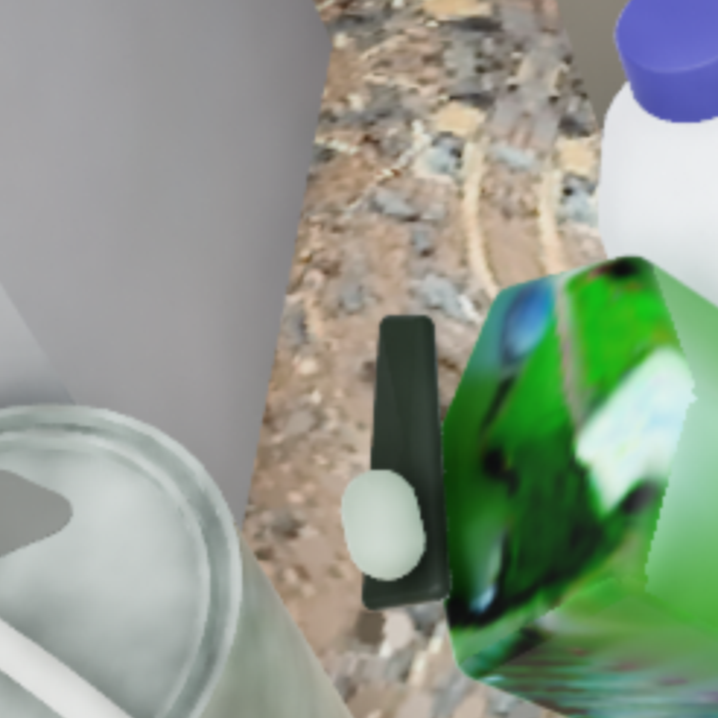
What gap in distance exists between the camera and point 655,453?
0.683 metres

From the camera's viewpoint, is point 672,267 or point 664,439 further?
point 672,267

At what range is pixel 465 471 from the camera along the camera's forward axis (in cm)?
75.1

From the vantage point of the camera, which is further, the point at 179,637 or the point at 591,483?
the point at 179,637

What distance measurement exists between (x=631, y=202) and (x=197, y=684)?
7.60 inches

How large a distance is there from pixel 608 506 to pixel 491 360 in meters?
0.086

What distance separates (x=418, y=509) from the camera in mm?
735

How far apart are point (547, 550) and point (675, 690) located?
6.6cm

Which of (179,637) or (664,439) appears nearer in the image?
(664,439)

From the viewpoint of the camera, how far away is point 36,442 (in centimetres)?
83.4

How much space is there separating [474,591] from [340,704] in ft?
0.488

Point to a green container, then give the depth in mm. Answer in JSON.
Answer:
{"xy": [646, 605], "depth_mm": 687}

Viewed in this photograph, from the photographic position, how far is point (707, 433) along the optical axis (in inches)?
27.15

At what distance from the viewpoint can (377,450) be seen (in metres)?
0.759

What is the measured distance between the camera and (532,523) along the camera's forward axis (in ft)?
2.347

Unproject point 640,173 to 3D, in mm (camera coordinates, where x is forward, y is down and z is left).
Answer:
(756, -55, -83)

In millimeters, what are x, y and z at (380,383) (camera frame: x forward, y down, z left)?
(767, 7, -7)

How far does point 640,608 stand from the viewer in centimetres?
68.9
